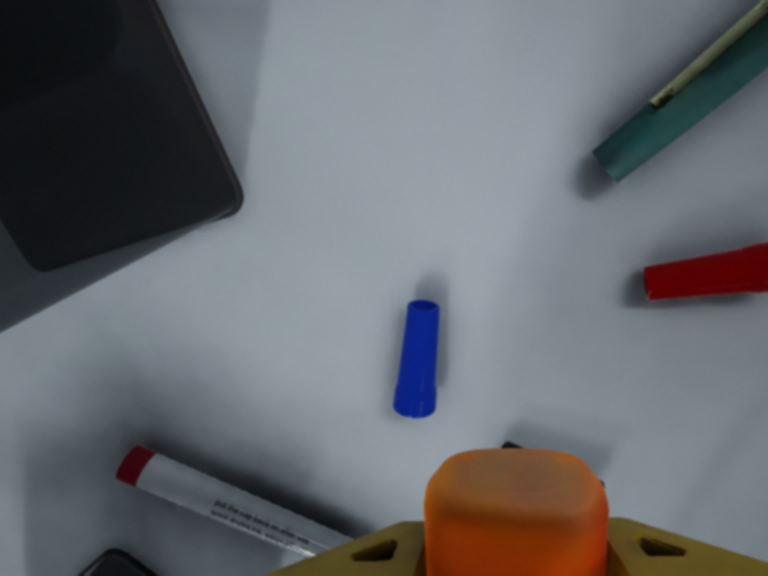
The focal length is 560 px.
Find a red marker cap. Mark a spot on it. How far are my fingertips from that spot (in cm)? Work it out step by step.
Where the fingertips would meet: at (511, 548), depth ≈ 8.8 cm
Red marker cap: at (715, 268), depth ≈ 15.0 cm
Forward = object depth - fingertip depth = 15.0 - 8.8 = 6.2 cm
Right of the fingertips ≈ 6.0 cm
Down from the fingertips ≈ -4.6 cm
Total distance = √(forward² + right² + down²) = √(6.2² + 6.0² + (-4.6)²) = 9.8 cm
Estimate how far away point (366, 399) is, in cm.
18.8
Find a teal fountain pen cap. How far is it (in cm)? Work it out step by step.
Location: (630, 151)
Opposite edges: (700, 56), (732, 95)
Size in pixels = √((732 - 700)² + (95 - 56)²) = 50 px
Physical size ≈ 1.3 cm
Depth = focal length · physical size / size in pixels = 560 · 1.3 / 50 = 14.6 cm
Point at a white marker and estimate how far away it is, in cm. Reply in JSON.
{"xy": [151, 478], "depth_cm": 19.4}
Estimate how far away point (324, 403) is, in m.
0.19
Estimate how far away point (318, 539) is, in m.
0.20
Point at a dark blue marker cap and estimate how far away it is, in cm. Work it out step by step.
Location: (420, 383)
Opposite edges: (412, 417), (425, 300)
Size in pixels = √((425 - 412)² + (417 - 300)²) = 118 px
Physical size ≈ 3.6 cm
Depth = focal length · physical size / size in pixels = 560 · 3.6 / 118 = 17.1 cm
